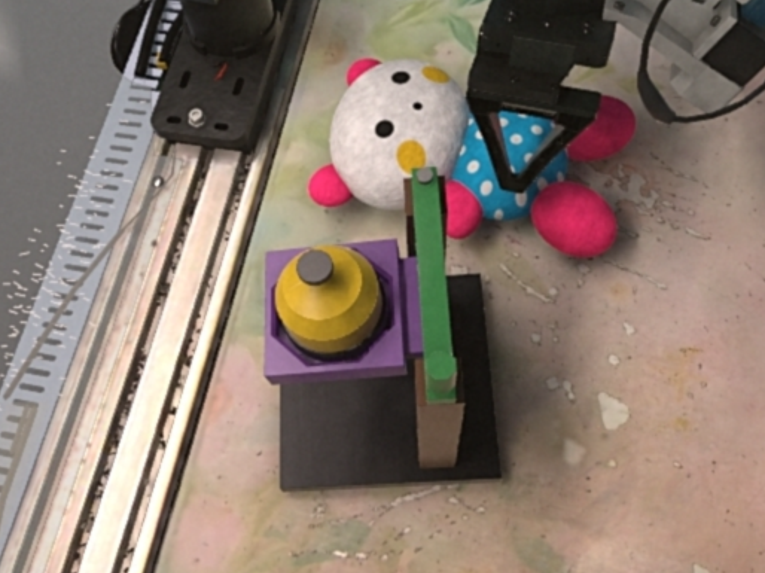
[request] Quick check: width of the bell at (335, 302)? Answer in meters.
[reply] Looks like 0.05 m.
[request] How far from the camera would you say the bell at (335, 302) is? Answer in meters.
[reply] That's 0.35 m.
